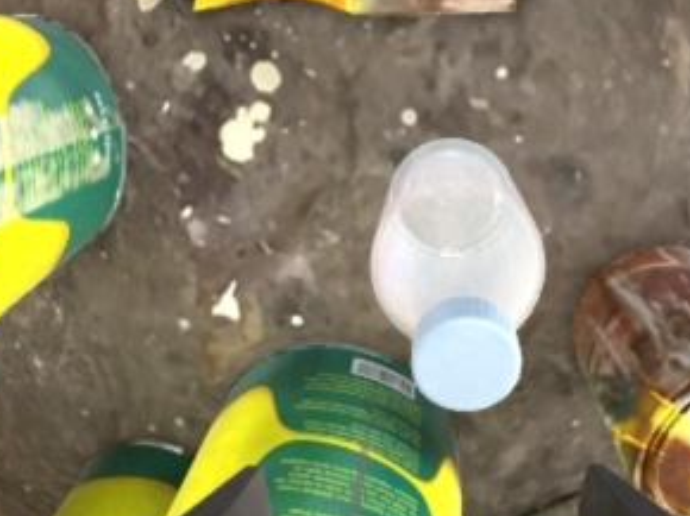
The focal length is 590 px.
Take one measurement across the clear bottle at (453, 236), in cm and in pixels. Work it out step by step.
Actual size ≈ 6.1 cm
Endpoints: (374, 244), (537, 228)
Size in the image = √((537 - 374)² + (244 - 228)²) = 164 px
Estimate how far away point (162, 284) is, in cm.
34.9
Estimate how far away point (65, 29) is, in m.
0.281
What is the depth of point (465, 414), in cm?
38.0
